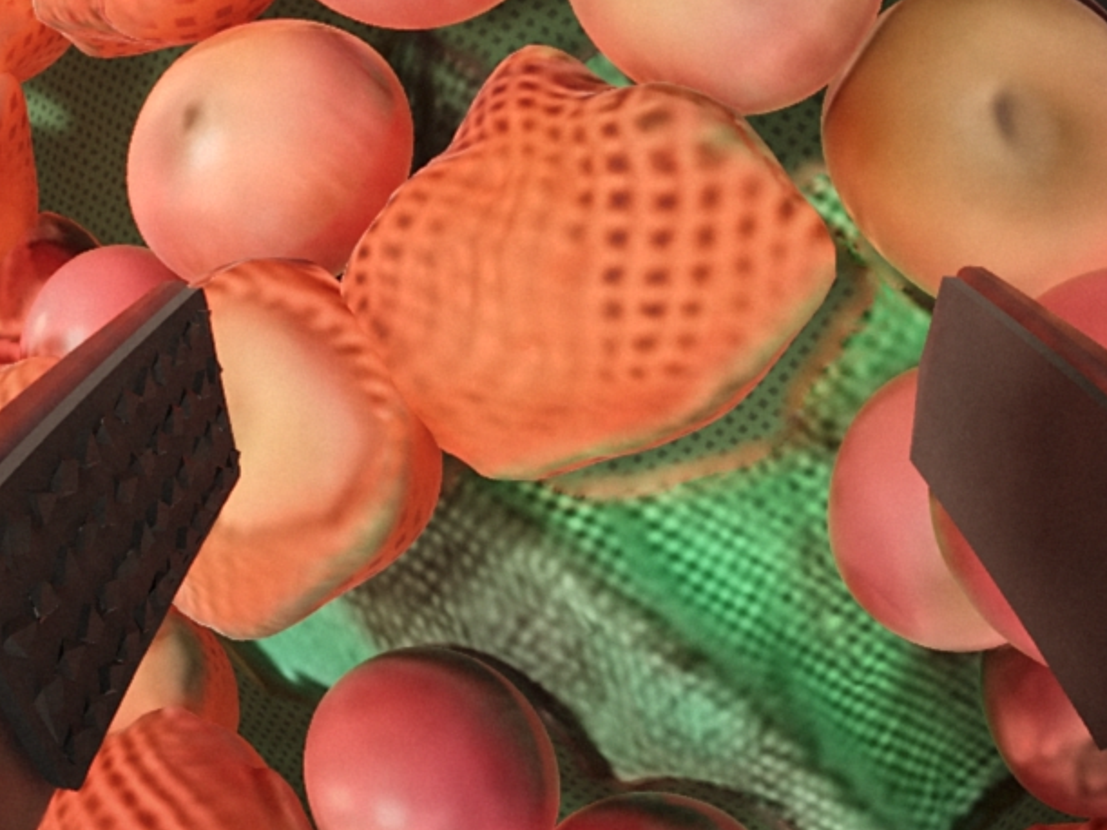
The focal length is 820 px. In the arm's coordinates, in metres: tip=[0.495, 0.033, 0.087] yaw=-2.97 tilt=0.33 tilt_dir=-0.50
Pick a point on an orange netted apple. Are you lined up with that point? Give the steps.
Orange netted apple: pixel (687, 258)
Where the gripper would land: (665, 281)
Gap right in the image ~ 0.005 m
Gap up in the image ~ 0.004 m
Image right, in the arm's axes = (cos(yaw), sin(yaw)) = (cos(-2.97), sin(-2.97)) = (-0.985, -0.171)
Image up, in the arm's axes = (-sin(yaw), cos(yaw)) = (0.171, -0.985)
Move = gap right * image right + gap up * image up = 0.005 * (-0.985, -0.171) + 0.004 * (0.171, -0.985) = (-0.004, -0.005) m
Target = tip + move = (0.495, 0.033) + (-0.004, -0.005) = (0.491, 0.028) m
Distance to move = sqrt((-0.004)**2 + (-0.005)**2) = 0.006 m
Lined up (within 0.02 m)? 0.006 < 0.02, so yes
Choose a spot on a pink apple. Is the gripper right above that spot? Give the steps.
Pink apple: pixel (419, 794)
Where the gripper would land: (665, 281)
Gap right in the image ~ -0.056 m
Gap up in the image ~ -0.129 m
Image right, in the arm's axes = (cos(yaw), sin(yaw)) = (cos(-2.97), sin(-2.97)) = (-0.985, -0.171)
Image up, in the arm's axes = (-sin(yaw), cos(yaw)) = (0.171, -0.985)
Move = gap right * image right + gap up * image up = -0.056 * (-0.985, -0.171) + (-0.129) * (0.171, -0.985) = (0.033, 0.137) m
Target = tip + move = (0.495, 0.033) + (0.033, 0.137) = (0.528, 0.170) m
Distance to move = sqrt(0.033**2 + 0.137**2) = 0.141 m
Lined up (within 0.02 m)? 0.141 >= 0.02, so no
